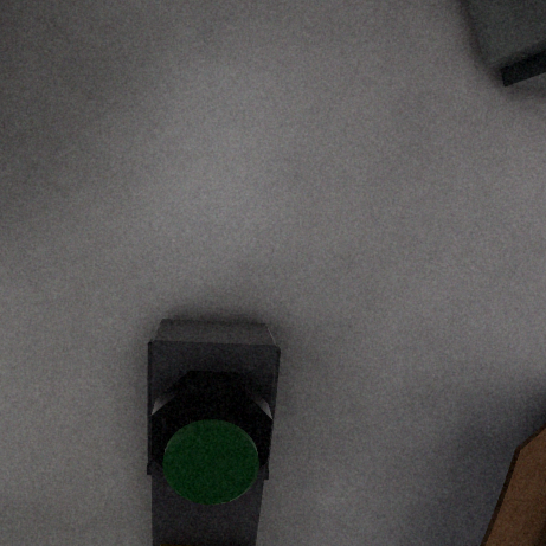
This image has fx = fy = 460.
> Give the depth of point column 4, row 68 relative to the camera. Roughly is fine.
about 7 inches
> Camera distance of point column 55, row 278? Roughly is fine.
about 8 inches
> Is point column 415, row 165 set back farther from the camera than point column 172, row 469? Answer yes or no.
yes
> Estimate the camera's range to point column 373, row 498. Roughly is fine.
about 9 inches
